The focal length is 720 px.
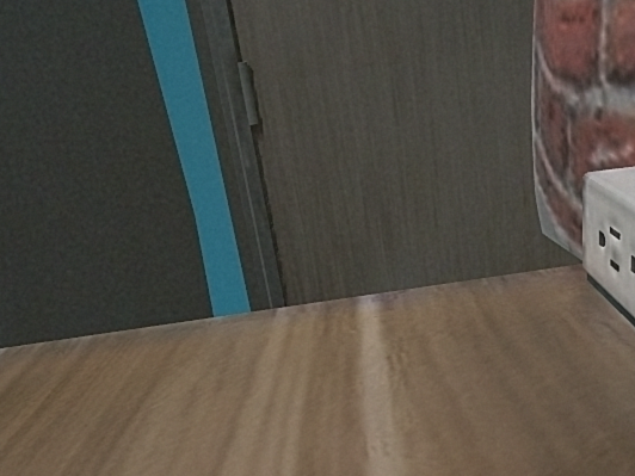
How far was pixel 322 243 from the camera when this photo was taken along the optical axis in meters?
1.55

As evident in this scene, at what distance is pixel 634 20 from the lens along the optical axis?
372 mm

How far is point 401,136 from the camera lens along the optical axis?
1.47 meters

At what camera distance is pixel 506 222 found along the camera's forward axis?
150.3cm

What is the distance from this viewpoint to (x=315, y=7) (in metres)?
1.40

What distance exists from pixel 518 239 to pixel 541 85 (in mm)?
1055

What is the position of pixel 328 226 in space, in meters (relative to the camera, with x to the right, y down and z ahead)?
(0.028, -0.025, 1.537)

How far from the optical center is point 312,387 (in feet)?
0.83

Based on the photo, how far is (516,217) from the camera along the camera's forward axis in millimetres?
1498

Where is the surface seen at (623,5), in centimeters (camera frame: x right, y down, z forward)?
(16.5, -12.5, 38.0)

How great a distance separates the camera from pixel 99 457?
0.767 feet

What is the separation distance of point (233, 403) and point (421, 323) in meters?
0.08

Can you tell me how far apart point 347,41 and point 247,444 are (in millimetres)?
1274

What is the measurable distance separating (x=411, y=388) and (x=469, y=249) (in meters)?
1.32

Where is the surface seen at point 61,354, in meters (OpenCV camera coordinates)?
(-0.110, 0.051, 0.318)

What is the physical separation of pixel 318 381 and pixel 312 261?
1309mm

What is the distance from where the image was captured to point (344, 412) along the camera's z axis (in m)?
0.23

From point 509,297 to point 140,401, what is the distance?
15.3 centimetres
